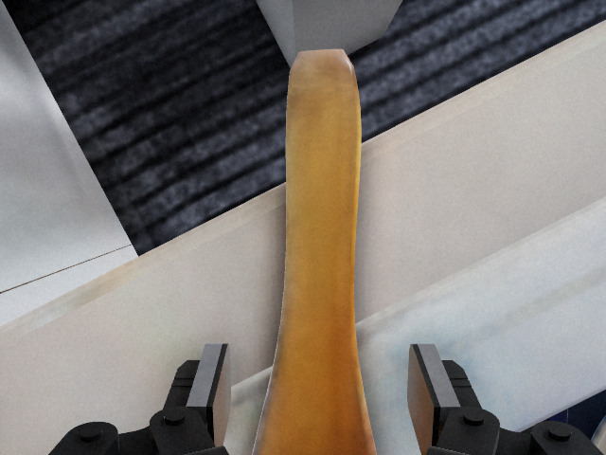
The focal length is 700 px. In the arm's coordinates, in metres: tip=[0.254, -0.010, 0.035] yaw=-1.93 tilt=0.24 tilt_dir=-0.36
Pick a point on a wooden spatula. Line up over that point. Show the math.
Wooden spatula: at (329, 147)
Spot straight below the gripper: (319, 368)
Offset right in the picture ≈ 0.003 m
Offset up in the picture ≈ 0.068 m
Picture right, in the arm's axes = (cos(yaw), sin(yaw)) = (cos(-1.93), sin(-1.93)) = (-0.352, -0.936)
Picture up, in the arm's axes = (-sin(yaw), cos(yaw)) = (0.936, -0.352)
Move = offset right * picture right + offset up * picture up = 0.003 * (-0.352, -0.936) + 0.068 * (0.936, -0.352) = (0.063, -0.027) m
Goal = tip + move = (0.254, -0.010) + (0.063, -0.027) = (0.317, -0.037) m
Length of the move = sqrt(0.063^2 + (-0.027)^2) = 0.069 m
Already lined up (within 0.02 m)? 0.069 >= 0.02, so no
